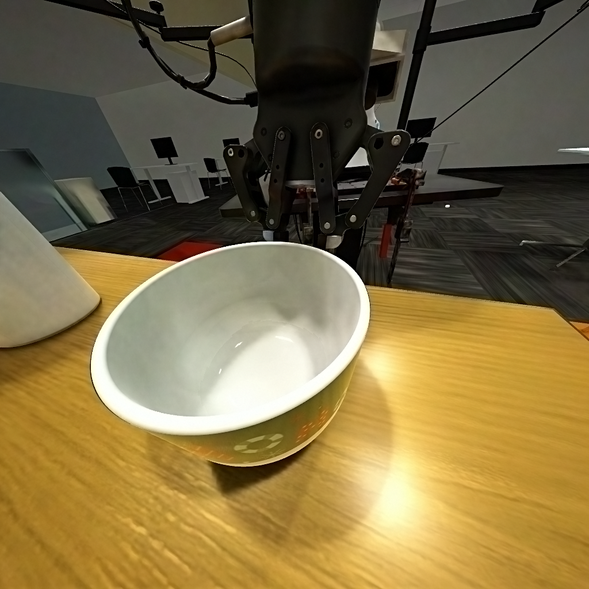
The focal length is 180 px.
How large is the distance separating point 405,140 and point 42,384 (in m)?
0.329

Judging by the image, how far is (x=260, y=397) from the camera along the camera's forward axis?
0.126 meters

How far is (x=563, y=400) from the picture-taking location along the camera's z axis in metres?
0.121

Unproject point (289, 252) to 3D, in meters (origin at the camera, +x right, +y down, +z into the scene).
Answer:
(-0.004, -0.031, 0.134)

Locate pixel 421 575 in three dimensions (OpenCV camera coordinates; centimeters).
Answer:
(5.3, 11.8, 7.5)

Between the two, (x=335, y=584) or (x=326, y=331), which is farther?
(x=326, y=331)

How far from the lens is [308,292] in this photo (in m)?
0.146

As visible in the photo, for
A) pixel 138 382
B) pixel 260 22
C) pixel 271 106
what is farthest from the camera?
pixel 271 106

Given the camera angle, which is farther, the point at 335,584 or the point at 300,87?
the point at 300,87

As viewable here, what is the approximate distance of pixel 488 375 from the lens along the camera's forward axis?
0.448ft

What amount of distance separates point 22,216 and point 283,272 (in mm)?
263

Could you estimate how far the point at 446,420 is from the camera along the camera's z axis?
4.57 inches

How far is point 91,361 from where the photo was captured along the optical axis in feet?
0.201

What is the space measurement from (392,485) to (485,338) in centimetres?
15.1

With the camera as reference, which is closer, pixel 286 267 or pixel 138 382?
pixel 138 382

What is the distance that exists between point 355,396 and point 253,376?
0.077 metres

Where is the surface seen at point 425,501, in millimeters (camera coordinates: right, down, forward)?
(66, 105, 90)

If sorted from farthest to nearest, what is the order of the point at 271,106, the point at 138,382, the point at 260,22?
the point at 271,106
the point at 260,22
the point at 138,382

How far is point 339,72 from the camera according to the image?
0.328 ft

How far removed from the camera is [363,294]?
81 millimetres

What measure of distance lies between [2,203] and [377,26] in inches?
23.75

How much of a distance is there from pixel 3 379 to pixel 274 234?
270 mm

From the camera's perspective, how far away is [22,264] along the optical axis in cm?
16.5
